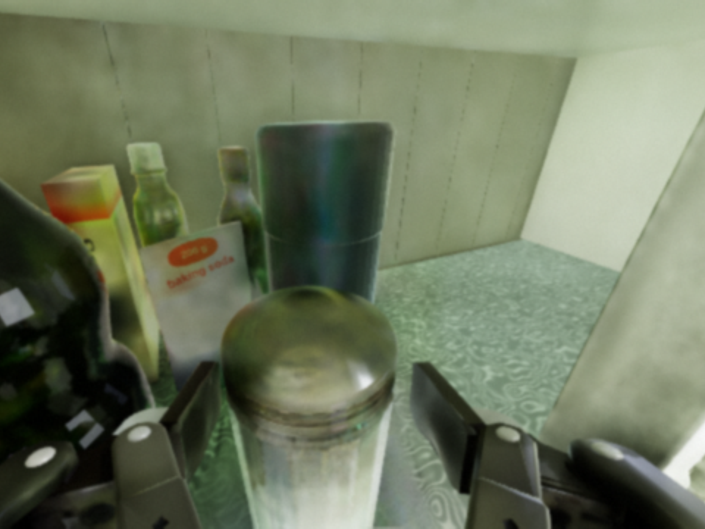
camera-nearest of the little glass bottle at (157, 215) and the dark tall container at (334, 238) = The dark tall container.
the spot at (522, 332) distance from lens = 35.2 centimetres.
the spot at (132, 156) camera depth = 20.5 centimetres.
